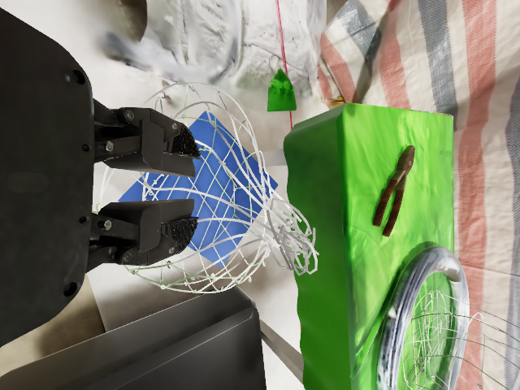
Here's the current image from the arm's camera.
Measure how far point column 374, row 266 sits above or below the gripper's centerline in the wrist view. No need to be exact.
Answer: A correction of 5 inches down.
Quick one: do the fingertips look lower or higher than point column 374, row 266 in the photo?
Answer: The fingertips are higher in the photo.
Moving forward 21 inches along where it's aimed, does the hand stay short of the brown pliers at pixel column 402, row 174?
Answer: nope
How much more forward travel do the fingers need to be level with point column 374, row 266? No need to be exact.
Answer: It's 8 inches.
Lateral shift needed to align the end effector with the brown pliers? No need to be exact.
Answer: About 12 inches to the right, I think.
